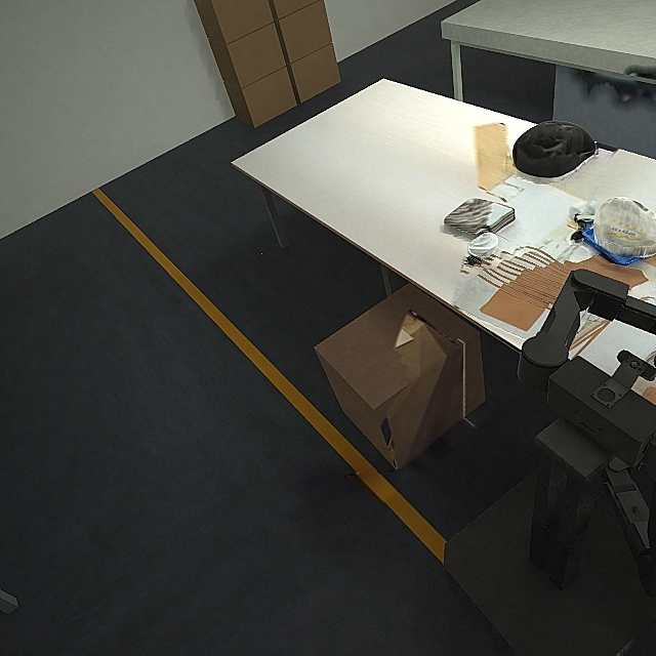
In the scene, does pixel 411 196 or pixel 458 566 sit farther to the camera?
pixel 411 196

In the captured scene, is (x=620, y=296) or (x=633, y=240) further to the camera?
(x=633, y=240)

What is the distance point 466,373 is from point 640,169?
1296mm

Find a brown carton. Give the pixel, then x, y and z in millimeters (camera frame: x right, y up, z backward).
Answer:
[413, 343], at (380, -71, -2427)

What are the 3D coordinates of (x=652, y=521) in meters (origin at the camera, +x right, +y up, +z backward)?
(0.792, -0.472, -1.333)

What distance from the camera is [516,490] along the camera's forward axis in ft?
7.192

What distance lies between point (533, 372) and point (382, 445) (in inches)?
47.23

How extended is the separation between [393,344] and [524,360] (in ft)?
3.276

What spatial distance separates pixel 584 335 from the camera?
6.568 feet

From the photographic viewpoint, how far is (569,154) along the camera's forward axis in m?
2.697

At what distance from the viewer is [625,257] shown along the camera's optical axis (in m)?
2.219

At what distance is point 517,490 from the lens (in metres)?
2.191

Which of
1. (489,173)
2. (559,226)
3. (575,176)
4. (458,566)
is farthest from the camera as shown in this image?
(489,173)

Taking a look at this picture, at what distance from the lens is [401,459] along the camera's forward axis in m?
2.612

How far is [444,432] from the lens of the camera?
8.919 feet

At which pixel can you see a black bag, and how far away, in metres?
(537, 152), 2.742 metres

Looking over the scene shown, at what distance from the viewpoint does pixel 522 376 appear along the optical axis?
1.518 m

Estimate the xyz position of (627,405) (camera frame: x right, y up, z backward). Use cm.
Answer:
(71.7, -18.5, -130.7)

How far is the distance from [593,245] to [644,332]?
547 millimetres
